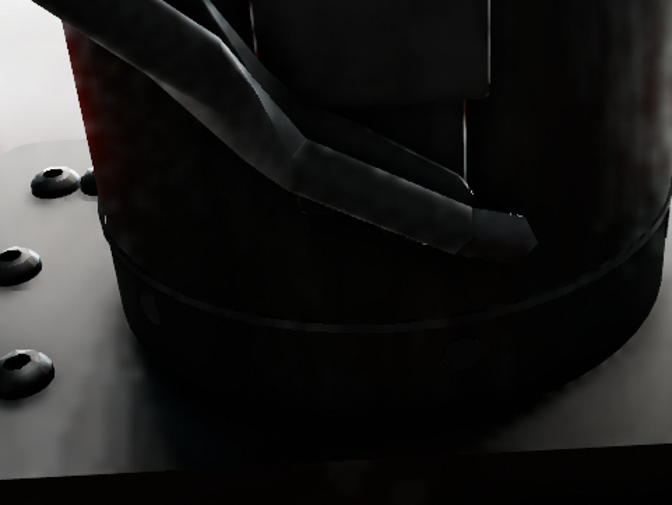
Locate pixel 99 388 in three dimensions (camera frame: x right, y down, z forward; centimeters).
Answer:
(-2.1, 1.2, 9.9)

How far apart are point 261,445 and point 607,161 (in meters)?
0.04

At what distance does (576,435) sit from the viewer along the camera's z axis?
89mm

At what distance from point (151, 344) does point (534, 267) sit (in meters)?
0.04

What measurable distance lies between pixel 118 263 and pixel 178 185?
0.064ft

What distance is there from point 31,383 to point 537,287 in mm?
46

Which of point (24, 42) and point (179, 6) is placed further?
point (24, 42)

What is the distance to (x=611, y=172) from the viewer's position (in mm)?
86

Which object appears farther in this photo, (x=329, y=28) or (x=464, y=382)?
(x=464, y=382)

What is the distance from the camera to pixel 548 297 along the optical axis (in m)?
0.09

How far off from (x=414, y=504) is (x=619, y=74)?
0.128ft

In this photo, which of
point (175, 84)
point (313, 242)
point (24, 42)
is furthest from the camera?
point (24, 42)

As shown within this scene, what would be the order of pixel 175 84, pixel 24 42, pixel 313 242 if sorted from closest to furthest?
pixel 175 84
pixel 313 242
pixel 24 42

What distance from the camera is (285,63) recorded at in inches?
2.68

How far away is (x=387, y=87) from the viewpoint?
69 millimetres

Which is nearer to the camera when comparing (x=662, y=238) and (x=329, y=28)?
(x=329, y=28)

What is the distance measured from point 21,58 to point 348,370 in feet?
1.52

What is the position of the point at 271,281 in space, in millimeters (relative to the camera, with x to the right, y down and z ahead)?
(-5, 2, 86)

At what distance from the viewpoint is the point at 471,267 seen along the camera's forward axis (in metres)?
0.08

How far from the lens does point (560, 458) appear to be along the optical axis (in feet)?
0.29

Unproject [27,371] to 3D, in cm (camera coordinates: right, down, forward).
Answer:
(-2.8, 1.1, 9.9)

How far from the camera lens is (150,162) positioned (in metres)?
0.09

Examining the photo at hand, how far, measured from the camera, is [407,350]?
3.44 inches
